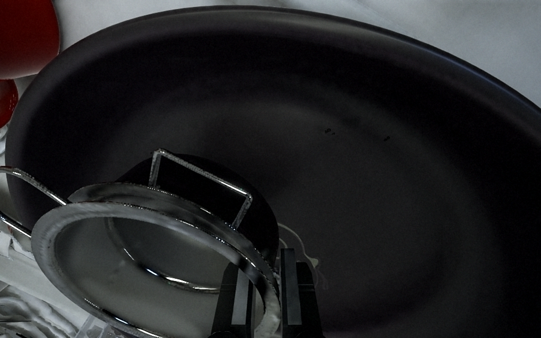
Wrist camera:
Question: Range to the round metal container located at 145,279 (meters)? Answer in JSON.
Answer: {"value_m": 0.136}

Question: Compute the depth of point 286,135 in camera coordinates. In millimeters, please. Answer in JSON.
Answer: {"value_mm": 131}

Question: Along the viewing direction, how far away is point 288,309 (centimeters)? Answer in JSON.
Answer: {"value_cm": 8.0}

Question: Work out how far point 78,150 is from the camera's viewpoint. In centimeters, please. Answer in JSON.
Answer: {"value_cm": 14.0}

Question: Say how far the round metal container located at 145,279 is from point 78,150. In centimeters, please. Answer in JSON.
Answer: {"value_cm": 8.6}

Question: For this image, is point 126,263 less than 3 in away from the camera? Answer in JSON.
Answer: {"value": false}

